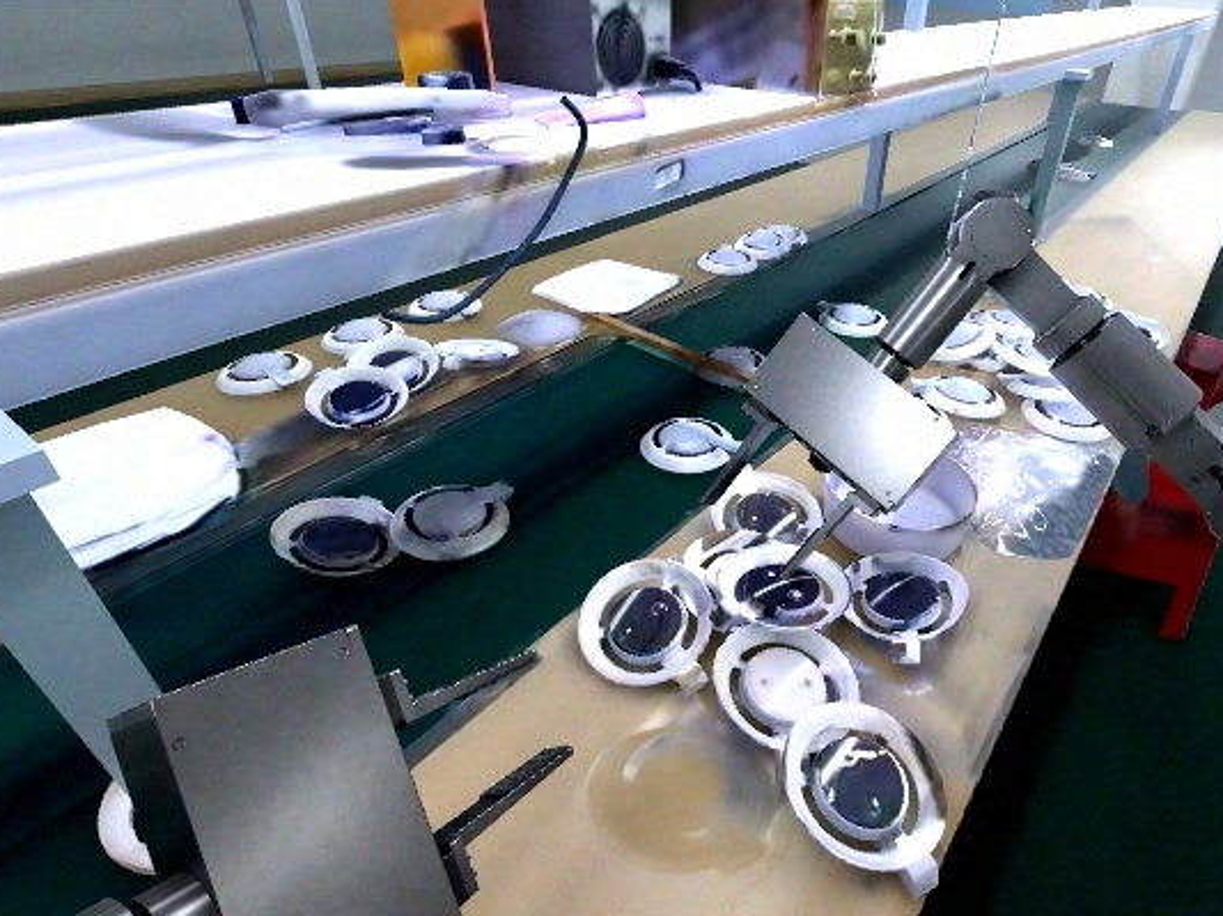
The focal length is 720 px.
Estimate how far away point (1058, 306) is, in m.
0.599
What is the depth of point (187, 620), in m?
0.742
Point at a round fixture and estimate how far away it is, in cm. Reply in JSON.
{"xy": [843, 788], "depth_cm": 56.7}
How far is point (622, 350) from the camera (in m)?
1.283
